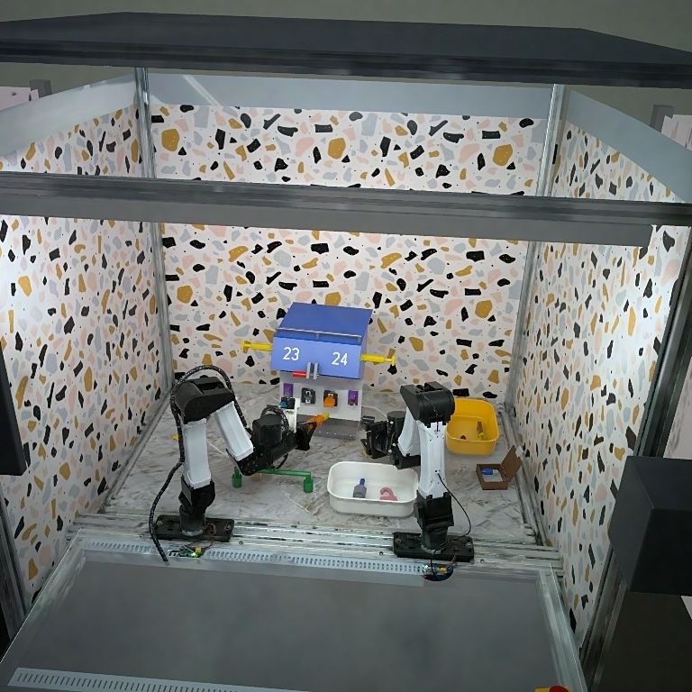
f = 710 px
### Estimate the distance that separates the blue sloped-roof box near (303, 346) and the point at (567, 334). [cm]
73 centimeters

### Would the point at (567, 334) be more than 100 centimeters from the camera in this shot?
yes

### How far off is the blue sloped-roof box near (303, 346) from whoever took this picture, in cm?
200 centimeters

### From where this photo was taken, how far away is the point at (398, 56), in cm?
102 centimeters

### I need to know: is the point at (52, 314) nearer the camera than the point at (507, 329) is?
yes

